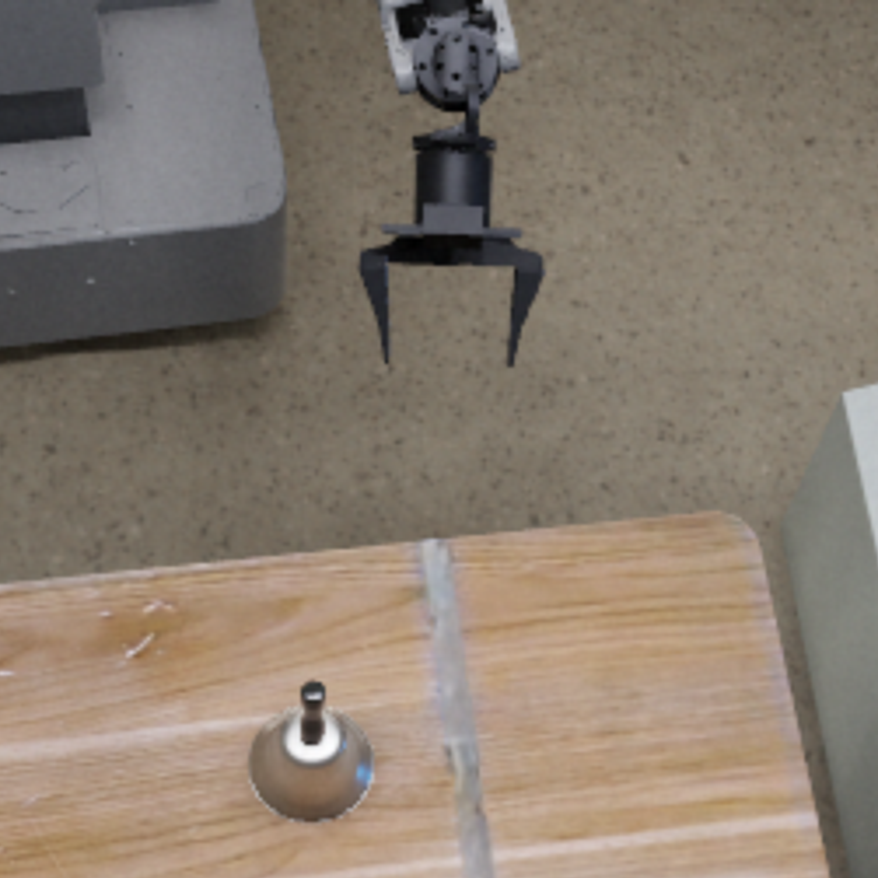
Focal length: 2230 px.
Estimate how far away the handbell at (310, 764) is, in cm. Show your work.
Actual span ≈ 7.7 cm
Opposite edges: (267, 807), (355, 720)
Span in pixels = √((355 − 267)² + (807 − 720)²) = 124 px
Depth = focal length × actual span / span in pixels = 2230 × 7.7 / 124 = 138.5 cm
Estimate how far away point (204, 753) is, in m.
1.38
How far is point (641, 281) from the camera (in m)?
2.59
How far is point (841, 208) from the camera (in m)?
2.67
